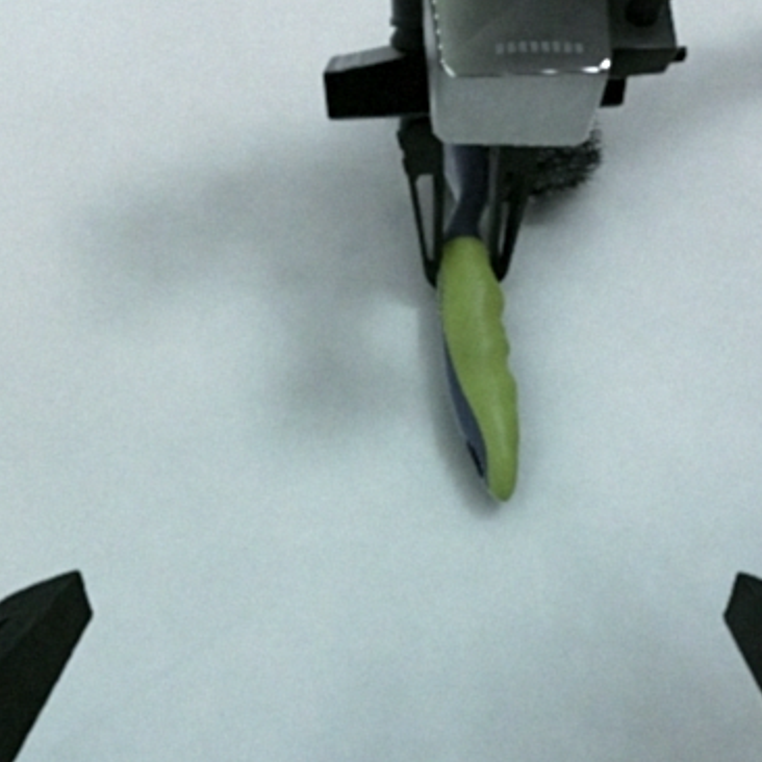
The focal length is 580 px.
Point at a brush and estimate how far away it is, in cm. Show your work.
Position in the image: (475, 342)
Edge pixels: (439, 325), (501, 318)
Span in pixels = √((501 - 439)² + (325 - 318)²) = 62 px
Physical span ≈ 2.6 cm
Depth = focal length · physical span / span in pixels = 580 · 2.6 / 62 = 24.3 cm
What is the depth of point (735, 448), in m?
0.249
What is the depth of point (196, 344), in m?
0.270
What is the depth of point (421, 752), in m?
0.204
